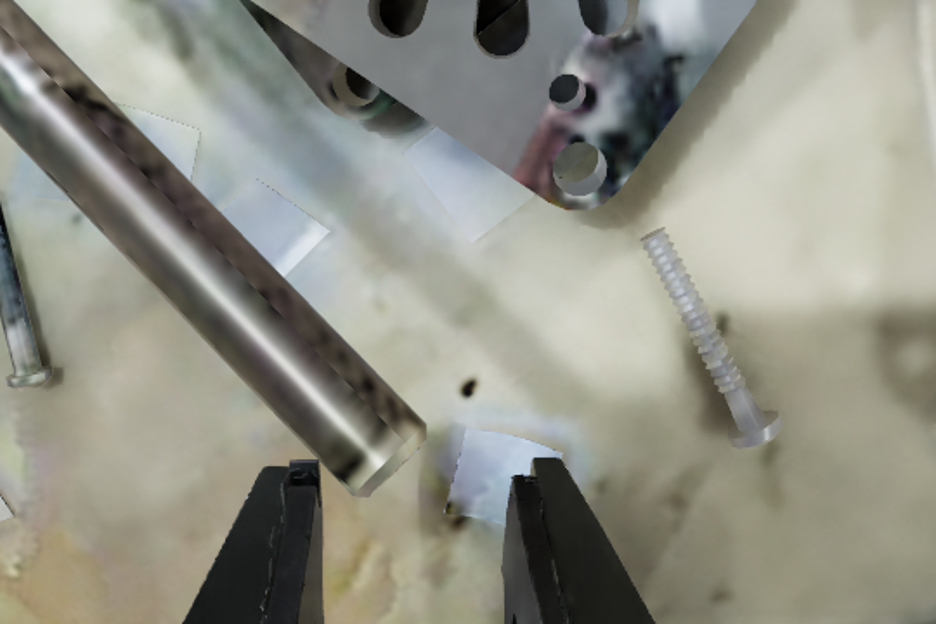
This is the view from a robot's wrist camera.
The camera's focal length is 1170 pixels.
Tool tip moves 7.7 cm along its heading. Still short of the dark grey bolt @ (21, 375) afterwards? No.
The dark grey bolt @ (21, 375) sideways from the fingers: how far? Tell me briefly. Approximately 5.4 cm left.
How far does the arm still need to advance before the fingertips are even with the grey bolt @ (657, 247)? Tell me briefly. Approx. 4.7 cm.
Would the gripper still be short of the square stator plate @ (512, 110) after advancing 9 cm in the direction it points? No.
